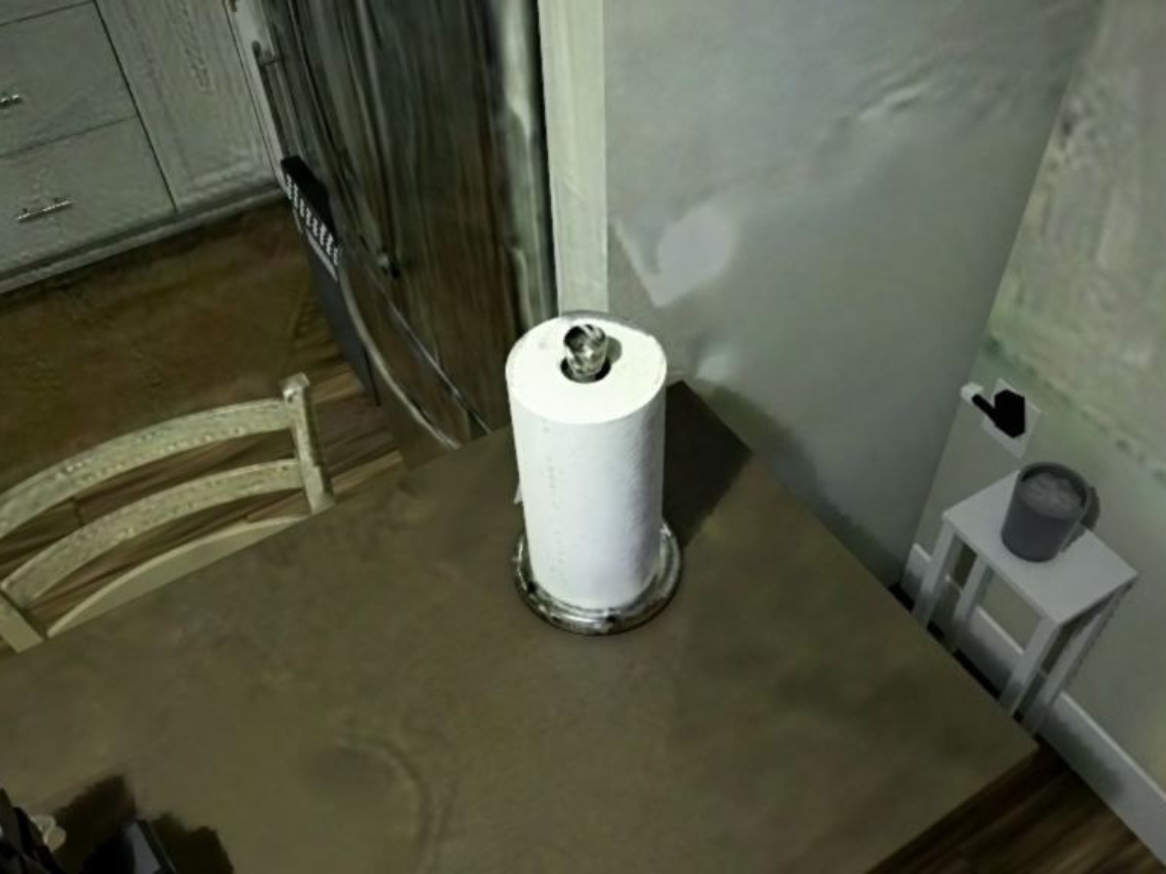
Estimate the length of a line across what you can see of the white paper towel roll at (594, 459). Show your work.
Actual size ~ 13.4 cm
Opposite edges: (518, 459), (663, 459)
Apparent size = 663 - 518 = 145 px
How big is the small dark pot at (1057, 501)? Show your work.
Actual size ~ 15.3 cm
Opposite edges: (1012, 553), (1069, 467)
Apparent size = sqrt((1069 - 1012)**2 + (553 - 467)**2) = 103 px
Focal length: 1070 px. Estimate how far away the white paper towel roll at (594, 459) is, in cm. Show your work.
Depth = focal length * actual size / apparent size = 1070 * 13.4 / 145 = 98.9 cm
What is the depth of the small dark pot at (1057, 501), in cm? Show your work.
Depth = focal length * actual size / apparent size = 1070 * 15.3 / 103 = 158.9 cm
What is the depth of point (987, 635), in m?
2.007
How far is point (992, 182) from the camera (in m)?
1.429
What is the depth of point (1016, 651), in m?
1.949
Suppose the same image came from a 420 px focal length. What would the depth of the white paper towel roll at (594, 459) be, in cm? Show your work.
Depth = focal length * actual size / apparent size = 420 * 13.4 / 145 = 38.8 cm
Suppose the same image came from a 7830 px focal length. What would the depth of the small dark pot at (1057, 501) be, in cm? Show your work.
Depth = focal length * actual size / apparent size = 7830 * 15.3 / 103 = 1163.1 cm
